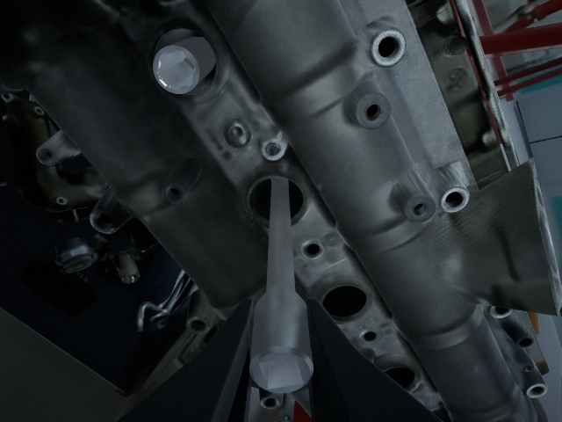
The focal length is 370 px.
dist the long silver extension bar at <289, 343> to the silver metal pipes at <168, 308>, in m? around 0.816 metres
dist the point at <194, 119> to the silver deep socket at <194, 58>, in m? around 0.034 metres
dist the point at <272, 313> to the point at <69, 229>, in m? around 0.773 metres
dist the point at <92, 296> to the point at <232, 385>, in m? around 0.773 metres
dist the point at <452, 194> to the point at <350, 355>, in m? around 0.142 metres
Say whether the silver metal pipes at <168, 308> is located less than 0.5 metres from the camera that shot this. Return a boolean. false
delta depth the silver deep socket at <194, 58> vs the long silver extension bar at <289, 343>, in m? around 0.067 metres
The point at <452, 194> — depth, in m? around 0.192 metres
